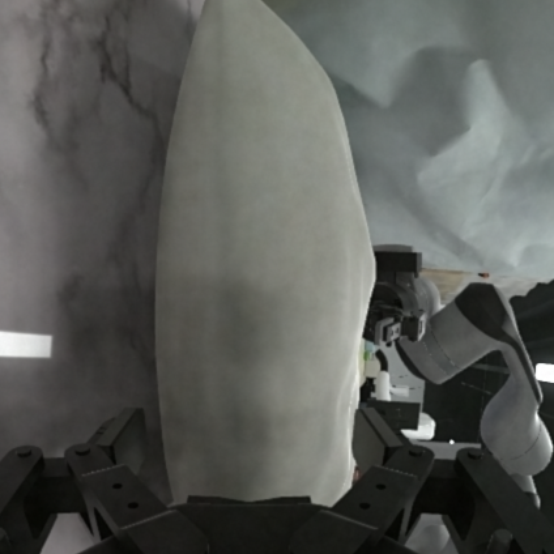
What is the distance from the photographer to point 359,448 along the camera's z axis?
135 mm

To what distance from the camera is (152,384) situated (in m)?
0.192

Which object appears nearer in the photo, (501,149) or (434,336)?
(434,336)

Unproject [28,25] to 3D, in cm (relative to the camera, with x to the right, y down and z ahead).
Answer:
(-9.0, -9.6, 9.9)

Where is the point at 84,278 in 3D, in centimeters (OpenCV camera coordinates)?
(-7.9, 0.0, 14.4)

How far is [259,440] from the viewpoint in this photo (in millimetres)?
142

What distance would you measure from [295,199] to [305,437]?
4.06 inches

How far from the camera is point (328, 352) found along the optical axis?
0.170 m

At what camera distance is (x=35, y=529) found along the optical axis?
77 mm

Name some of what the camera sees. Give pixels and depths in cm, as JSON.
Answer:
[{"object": "white pillow", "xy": [265, 312], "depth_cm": 14.1}]

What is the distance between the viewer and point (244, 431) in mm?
140

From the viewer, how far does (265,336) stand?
0.141 metres

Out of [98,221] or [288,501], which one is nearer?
[288,501]

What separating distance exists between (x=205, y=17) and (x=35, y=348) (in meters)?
0.148

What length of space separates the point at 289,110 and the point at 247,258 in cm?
6.9

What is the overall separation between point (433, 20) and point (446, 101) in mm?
217

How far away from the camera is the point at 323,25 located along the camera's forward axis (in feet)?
1.841

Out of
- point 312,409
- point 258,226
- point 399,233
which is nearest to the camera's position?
point 258,226
